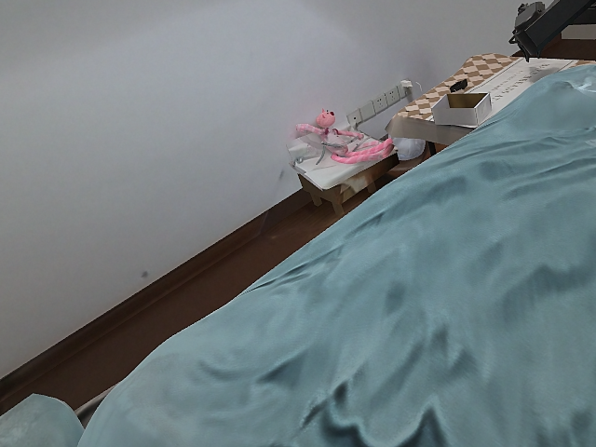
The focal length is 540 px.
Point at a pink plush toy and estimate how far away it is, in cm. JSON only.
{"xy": [341, 150], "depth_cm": 268.6}
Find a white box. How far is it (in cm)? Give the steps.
Position in the image: (471, 106)
Endpoints: (431, 109), (491, 109)
Apparent size = 491 − 431 = 60 px
Actual size ≈ 22.0 cm
Depth = focal length × actual size ÷ apparent size = 540 × 22.0 ÷ 60 = 198.0 cm
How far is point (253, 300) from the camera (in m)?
1.301
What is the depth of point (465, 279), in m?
1.222
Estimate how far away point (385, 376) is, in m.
1.081
